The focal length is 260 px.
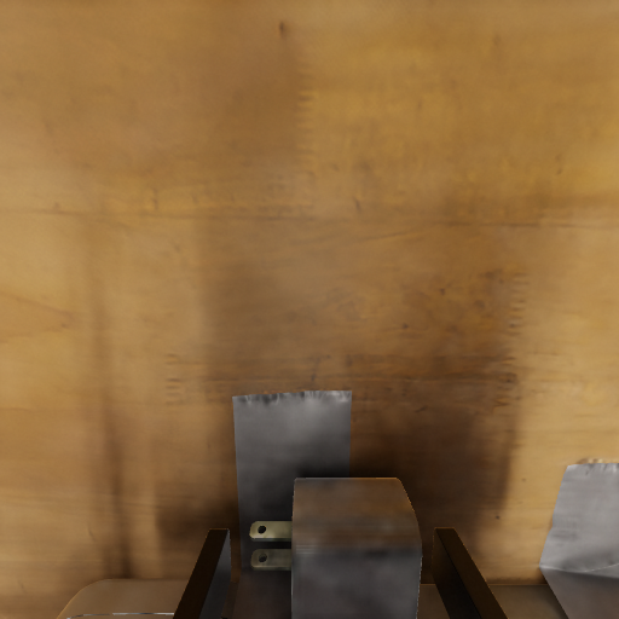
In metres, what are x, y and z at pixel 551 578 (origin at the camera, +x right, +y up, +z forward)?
(0.106, -0.117, 0.113)

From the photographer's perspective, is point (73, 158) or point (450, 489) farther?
point (450, 489)

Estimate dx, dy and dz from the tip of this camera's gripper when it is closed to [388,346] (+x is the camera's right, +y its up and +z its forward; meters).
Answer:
(0.022, 0.077, -0.010)

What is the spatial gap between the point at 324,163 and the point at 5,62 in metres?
0.107

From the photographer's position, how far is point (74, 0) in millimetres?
81

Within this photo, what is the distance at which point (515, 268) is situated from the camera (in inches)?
3.76

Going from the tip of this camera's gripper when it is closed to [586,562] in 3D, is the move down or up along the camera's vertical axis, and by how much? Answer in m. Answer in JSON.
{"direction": "down", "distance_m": 0.022}

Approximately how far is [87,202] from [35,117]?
0.030 metres

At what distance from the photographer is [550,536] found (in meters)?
0.114

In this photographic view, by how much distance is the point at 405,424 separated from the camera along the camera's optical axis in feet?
0.346

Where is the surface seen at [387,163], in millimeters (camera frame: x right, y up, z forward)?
(27, 50, 89)

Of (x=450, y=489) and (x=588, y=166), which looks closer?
(x=588, y=166)

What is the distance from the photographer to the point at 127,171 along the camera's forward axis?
89 millimetres

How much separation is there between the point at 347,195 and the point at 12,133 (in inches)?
4.51

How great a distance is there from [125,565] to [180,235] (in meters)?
0.147

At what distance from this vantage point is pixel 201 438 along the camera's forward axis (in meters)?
0.106

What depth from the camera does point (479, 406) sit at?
10.4cm

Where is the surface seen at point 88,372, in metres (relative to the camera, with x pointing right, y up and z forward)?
(-0.086, -0.025, 0.101)

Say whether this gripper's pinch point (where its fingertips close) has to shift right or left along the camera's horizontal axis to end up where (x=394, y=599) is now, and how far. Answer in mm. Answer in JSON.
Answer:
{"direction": "right", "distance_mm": 19}

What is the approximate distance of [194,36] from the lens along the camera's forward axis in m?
0.083

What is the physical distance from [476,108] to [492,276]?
57mm

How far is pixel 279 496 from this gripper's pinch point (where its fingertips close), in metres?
0.024

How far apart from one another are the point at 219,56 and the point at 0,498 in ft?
0.632

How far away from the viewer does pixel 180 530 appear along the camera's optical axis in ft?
0.371
